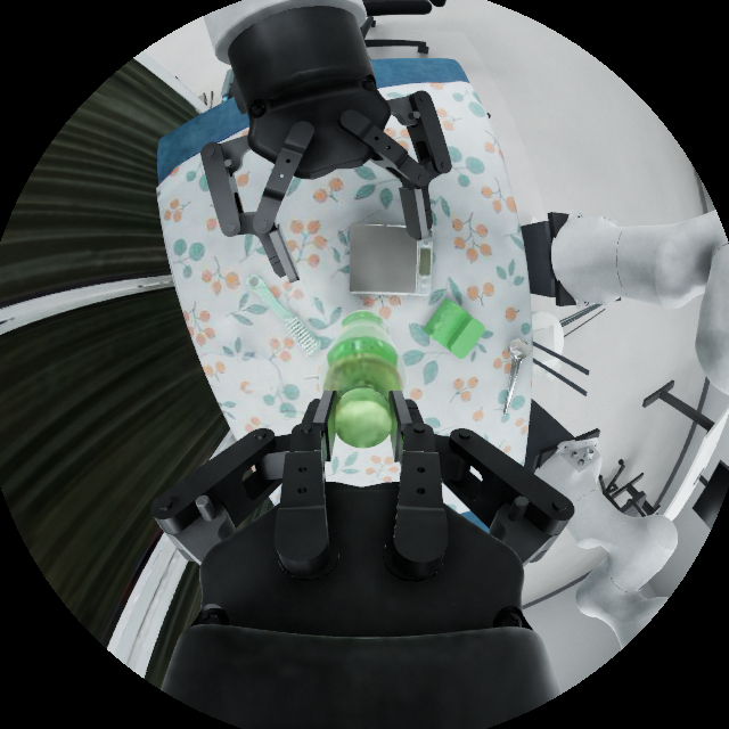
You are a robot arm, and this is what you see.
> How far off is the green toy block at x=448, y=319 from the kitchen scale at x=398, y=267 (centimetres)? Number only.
10.4
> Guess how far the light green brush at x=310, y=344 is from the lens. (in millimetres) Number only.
388
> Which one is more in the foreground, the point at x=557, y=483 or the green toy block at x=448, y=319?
green toy block at x=448, y=319
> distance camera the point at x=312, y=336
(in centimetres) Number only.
40.3
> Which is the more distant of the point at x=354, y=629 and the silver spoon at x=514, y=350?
silver spoon at x=514, y=350
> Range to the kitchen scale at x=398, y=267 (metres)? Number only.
0.356
